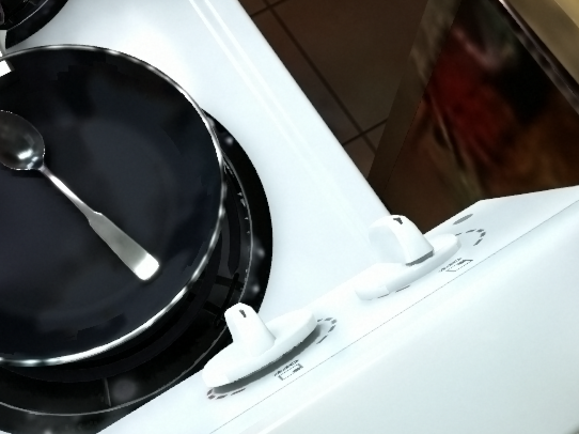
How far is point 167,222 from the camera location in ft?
1.63

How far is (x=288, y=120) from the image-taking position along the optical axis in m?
0.53

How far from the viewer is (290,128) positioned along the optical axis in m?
0.53

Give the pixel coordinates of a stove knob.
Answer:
(395,247)

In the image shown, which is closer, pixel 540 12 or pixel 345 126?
pixel 540 12

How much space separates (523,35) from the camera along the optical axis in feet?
2.19

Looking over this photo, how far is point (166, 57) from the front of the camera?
55.4 cm

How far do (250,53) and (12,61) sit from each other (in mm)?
161

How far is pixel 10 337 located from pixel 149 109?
0.555 feet

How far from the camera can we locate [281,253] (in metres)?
0.50

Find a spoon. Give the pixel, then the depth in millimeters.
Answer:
(3,132), 507 millimeters

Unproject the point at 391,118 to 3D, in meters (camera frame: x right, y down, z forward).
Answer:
(0.151, -0.147, 1.139)

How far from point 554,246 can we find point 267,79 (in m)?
0.33

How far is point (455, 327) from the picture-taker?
0.791ft

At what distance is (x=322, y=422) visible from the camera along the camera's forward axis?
0.23 metres

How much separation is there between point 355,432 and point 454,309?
0.05 metres

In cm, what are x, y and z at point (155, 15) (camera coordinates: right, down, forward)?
(-9.9, -14.8, 56.6)

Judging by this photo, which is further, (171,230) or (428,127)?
(428,127)

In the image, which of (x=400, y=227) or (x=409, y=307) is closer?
(x=409, y=307)
